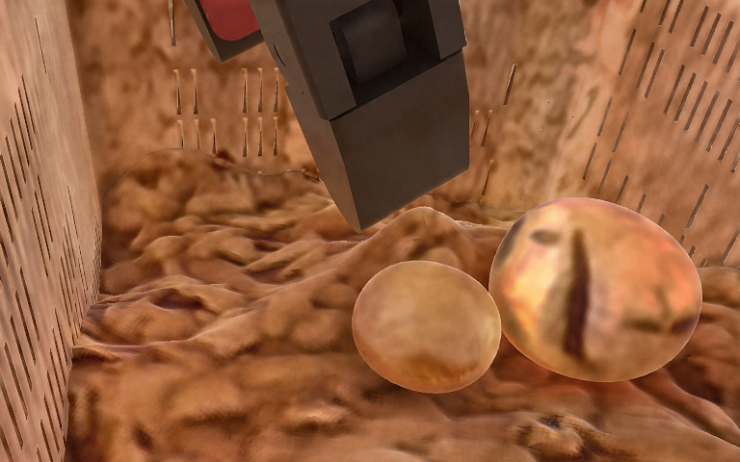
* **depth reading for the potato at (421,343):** 26.5 cm
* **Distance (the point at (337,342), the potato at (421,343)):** 6.0 cm
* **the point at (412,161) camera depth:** 19.4 cm
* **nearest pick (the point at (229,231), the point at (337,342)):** the point at (337,342)
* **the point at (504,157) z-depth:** 53.0 cm
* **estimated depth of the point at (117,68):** 42.0 cm
